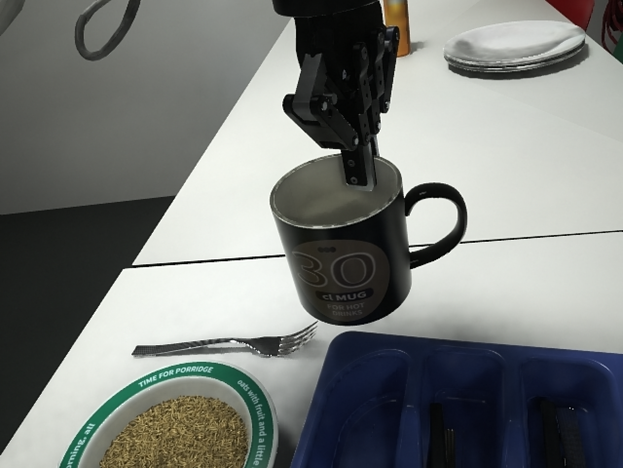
The direct distance between the white bowl @ x=125, y=404 and the grains @ x=164, y=417 works out to 34 mm.
By my estimate, the grains @ x=164, y=417 are 399 mm from the camera.
The z-distance from the camera to the surface at x=208, y=199 is 755 mm.
By my estimate, the white bowl @ x=125, y=404 is 399 mm from the camera.
The surface at x=529, y=107 and the surface at x=213, y=133 differ in depth, and the closer of them is the surface at x=529, y=107.
